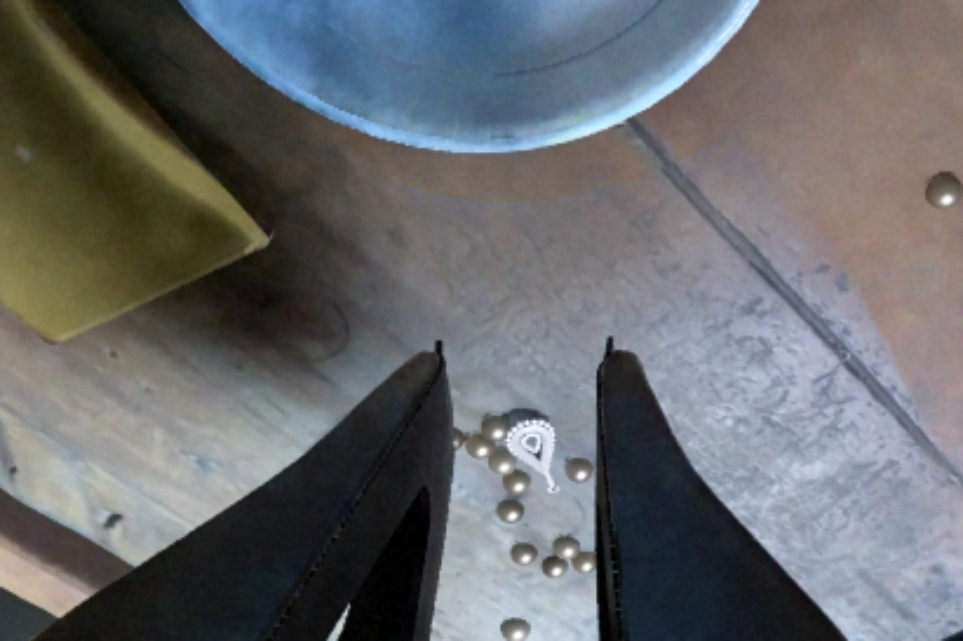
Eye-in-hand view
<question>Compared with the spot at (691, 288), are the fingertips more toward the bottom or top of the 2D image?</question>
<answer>bottom</answer>
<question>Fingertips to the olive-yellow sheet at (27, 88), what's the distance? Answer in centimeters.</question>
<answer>10.6 centimeters</answer>
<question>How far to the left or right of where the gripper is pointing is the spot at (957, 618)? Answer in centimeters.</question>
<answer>10.1 centimeters to the right</answer>
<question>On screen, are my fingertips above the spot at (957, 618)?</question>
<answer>yes</answer>
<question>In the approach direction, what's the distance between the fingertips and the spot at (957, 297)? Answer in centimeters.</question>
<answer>5.7 centimeters</answer>
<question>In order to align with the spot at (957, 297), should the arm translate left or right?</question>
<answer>right</answer>
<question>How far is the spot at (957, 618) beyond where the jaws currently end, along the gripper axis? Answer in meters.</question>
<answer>0.056 meters</answer>
